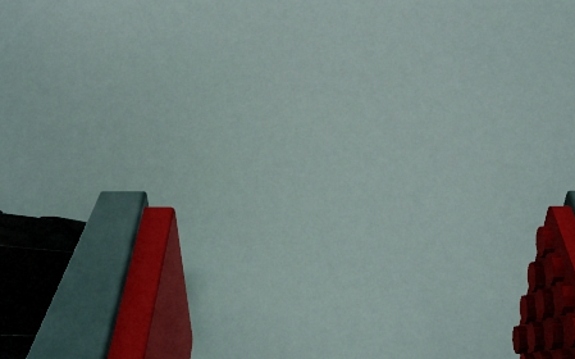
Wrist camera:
Tell me the distance between the camera and the spot at pixel (511,92). No need to be exact.
About 18 centimeters.

From the camera, how far is the spot at pixel (337,226)? No need to be exact.
It's 21 centimeters away.

Can you tell me whether the spot at pixel (105,203) or the spot at pixel (397,312) is closer to the camera?
It's the spot at pixel (105,203).

Estimate the camera's range to the spot at pixel (450,325). No need to be exact.
It's roughly 19 centimeters from the lens.

Estimate, in the real 3D scene, the distance from the spot at pixel (223,301) to the spot at pixel (450,325). No need to be exact.
Just about 7 centimeters.

How far does the spot at pixel (124,216) lie from the point of view of this shot? No need to be exact.
Maybe 8 centimeters.

Looking at this photo, what's the depth of the spot at pixel (223,301)? No need to be exact.
Depth: 23 centimeters.

